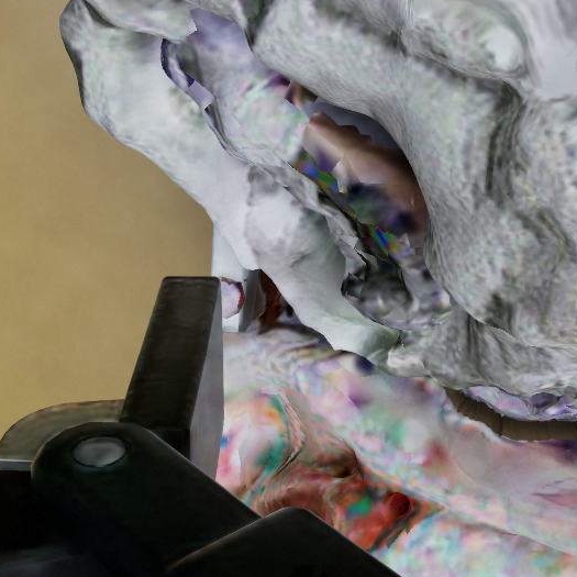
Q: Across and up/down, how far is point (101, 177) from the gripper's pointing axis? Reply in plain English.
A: It's 12.4 cm left and 9.6 cm down.
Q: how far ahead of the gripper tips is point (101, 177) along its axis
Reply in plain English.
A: Point (101, 177) is 30.9 cm ahead.
